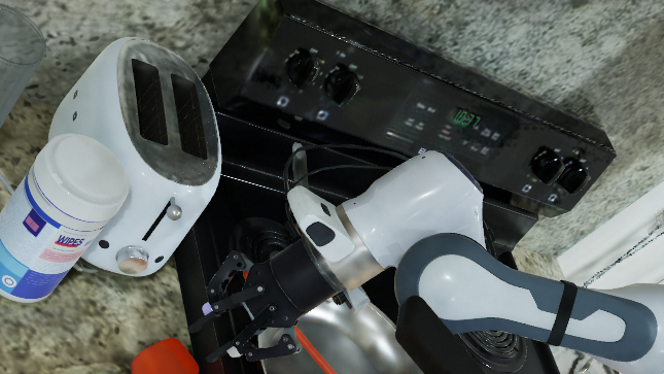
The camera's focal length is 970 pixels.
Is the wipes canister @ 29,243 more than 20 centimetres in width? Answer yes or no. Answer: no
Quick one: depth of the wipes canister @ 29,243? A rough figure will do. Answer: 110 centimetres
